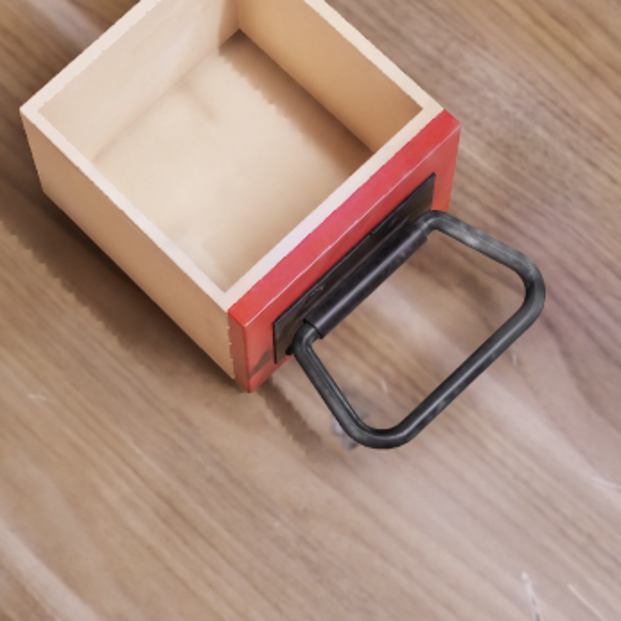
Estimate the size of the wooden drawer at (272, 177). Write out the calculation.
Physical span ≈ 19.1 cm
Edges: (116, 21), (475, 380)
Span in the image = √((475 − 116)² + (380 − 21)²) = 508 px
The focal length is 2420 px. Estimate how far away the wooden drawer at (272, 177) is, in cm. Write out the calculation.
Distance = focal length × physical span ÷ span in the image = 2420 × 19.1 ÷ 508 = 91.0 cm
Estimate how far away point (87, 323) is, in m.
0.971
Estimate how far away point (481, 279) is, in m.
0.963
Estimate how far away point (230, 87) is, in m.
1.000
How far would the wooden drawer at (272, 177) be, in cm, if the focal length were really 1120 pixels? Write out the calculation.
Distance = focal length × physical span ÷ span in the image = 1120 × 19.1 ÷ 508 = 42.1 cm
